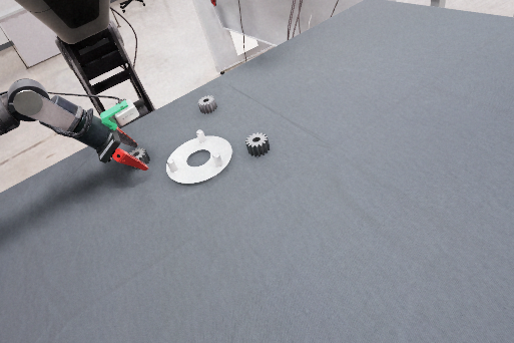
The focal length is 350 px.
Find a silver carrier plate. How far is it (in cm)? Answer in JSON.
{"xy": [218, 164], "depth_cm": 64.6}
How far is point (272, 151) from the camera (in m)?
0.65
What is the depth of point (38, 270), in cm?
58.8
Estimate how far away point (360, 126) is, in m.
0.64
